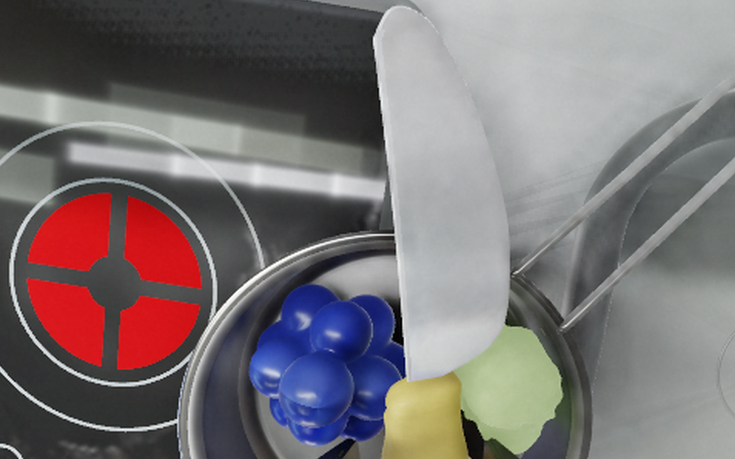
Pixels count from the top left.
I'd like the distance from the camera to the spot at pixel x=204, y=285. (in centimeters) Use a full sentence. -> The spot at pixel x=204, y=285 lies at roughly 14.5cm from the camera.
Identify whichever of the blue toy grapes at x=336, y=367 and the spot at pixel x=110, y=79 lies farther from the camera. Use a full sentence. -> Between the blue toy grapes at x=336, y=367 and the spot at pixel x=110, y=79, the more distant from the lens is the spot at pixel x=110, y=79.
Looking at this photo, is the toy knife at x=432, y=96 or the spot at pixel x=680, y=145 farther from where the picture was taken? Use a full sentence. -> Measured from the camera, the farther of the toy knife at x=432, y=96 and the spot at pixel x=680, y=145 is the spot at pixel x=680, y=145.
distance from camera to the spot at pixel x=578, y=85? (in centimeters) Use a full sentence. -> The camera's distance to the spot at pixel x=578, y=85 comes out to 12.8cm.
